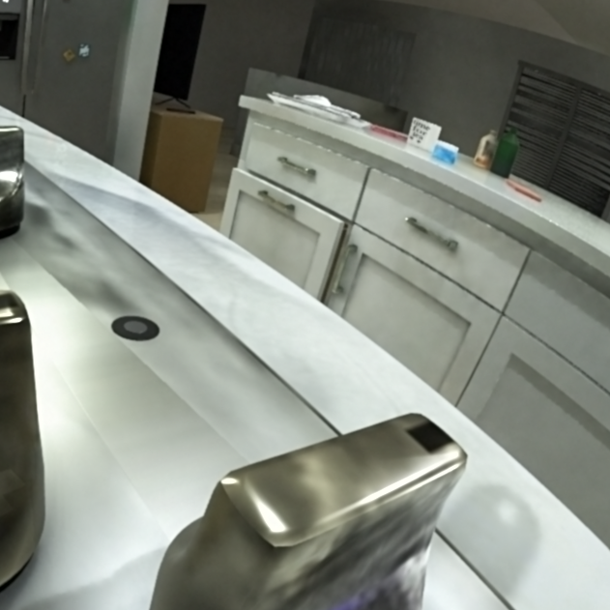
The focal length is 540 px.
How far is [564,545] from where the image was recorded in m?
0.145

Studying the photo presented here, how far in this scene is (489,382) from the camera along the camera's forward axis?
1224 mm

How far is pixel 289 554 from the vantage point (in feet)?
0.163

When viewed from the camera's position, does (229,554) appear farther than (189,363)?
No

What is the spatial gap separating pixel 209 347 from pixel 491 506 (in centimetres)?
10.3

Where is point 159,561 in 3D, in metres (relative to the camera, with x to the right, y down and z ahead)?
(-0.028, 0.050, 0.094)

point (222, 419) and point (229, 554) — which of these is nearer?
point (229, 554)

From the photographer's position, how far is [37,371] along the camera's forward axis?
0.136 metres

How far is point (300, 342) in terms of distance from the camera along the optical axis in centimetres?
20.5

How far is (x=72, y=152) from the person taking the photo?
415 mm

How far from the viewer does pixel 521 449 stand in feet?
3.839

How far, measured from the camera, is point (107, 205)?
29.9 centimetres

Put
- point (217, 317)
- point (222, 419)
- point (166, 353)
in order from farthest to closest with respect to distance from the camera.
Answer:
point (217, 317), point (166, 353), point (222, 419)

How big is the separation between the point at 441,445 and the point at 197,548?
37 mm

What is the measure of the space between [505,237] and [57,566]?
121.9cm

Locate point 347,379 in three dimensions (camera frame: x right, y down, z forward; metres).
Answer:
(0.015, 0.026, 0.191)

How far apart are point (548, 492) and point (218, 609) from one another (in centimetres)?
15.1
